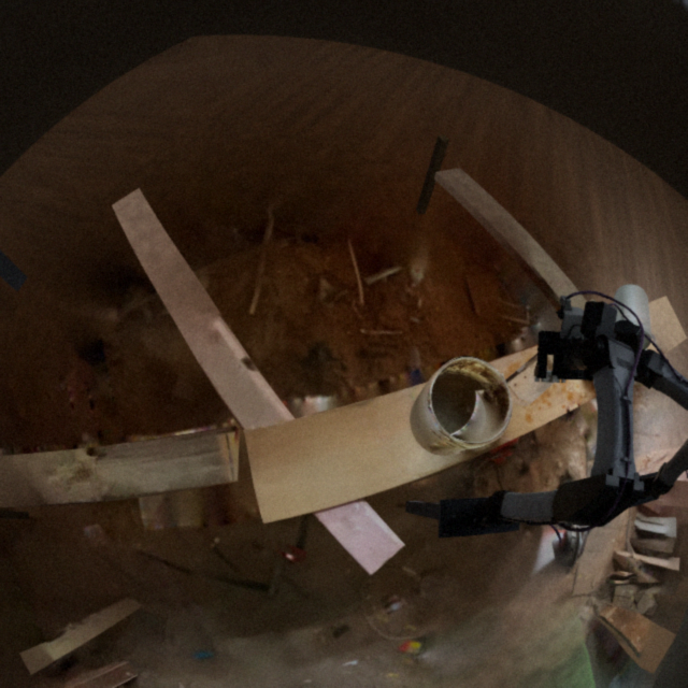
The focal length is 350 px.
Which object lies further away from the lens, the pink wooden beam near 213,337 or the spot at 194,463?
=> It would be the pink wooden beam near 213,337.
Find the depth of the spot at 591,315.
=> Somewhere near 526 millimeters.
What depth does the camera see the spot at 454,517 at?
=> 727 millimeters, roughly.
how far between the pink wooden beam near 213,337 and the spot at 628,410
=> Looks like 957 millimeters.
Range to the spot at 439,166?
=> Looks like 1563 millimeters.
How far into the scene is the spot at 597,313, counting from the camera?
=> That's 517 millimeters.
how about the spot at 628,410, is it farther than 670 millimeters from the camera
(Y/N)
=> N
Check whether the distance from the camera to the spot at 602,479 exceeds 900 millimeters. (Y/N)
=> N
